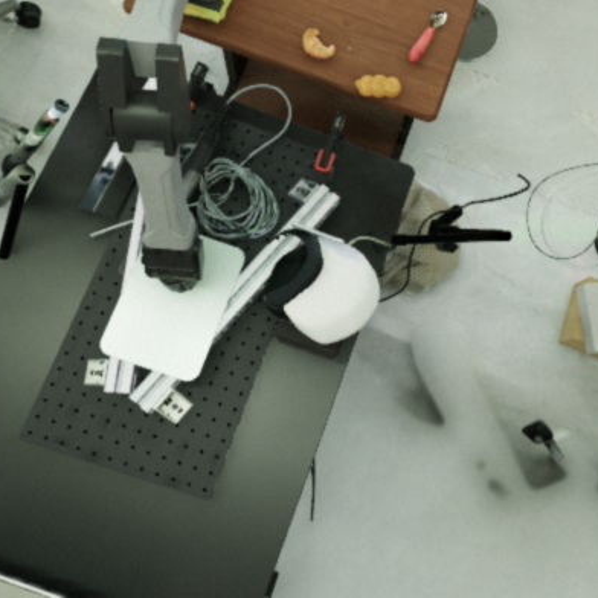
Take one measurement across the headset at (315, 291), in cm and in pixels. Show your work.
True span ≈ 18.8 cm
Opposite edges: (295, 347), (336, 238)
Span in pixels = √((336 - 295)² + (347 - 238)²) = 116 px
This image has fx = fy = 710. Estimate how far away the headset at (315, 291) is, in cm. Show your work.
Depth = focal length × true span / span in pixels = 710 × 18.8 / 116 = 115.1 cm
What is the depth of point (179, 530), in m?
1.083
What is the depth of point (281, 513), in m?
1.108
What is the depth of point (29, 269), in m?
1.157
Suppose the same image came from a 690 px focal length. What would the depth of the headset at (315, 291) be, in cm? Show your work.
Depth = focal length × true span / span in pixels = 690 × 18.8 / 116 = 111.8 cm
